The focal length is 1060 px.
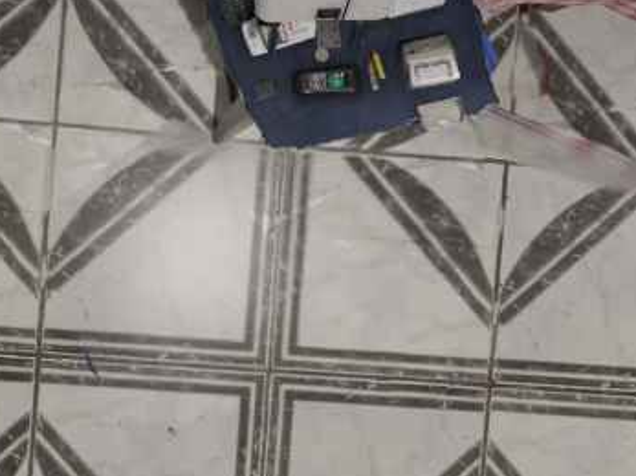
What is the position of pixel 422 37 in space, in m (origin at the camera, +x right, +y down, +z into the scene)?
(0.149, -0.288, 1.516)

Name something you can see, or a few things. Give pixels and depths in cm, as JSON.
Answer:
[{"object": "black glucose meter", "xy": [347, 79], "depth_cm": 148.6}]

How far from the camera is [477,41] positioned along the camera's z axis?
5.000 feet

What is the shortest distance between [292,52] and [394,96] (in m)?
0.159

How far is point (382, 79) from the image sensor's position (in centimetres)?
151.0

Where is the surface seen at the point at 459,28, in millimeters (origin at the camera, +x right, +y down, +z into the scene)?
(202, -302, 1521)

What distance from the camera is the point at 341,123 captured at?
150.4cm

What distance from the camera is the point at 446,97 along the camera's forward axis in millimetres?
1519

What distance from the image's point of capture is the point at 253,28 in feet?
4.824

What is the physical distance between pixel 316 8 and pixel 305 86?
0.980 feet

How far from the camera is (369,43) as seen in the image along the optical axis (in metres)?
1.508

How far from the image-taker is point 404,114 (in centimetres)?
151.3

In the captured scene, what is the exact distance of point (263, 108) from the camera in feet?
4.894
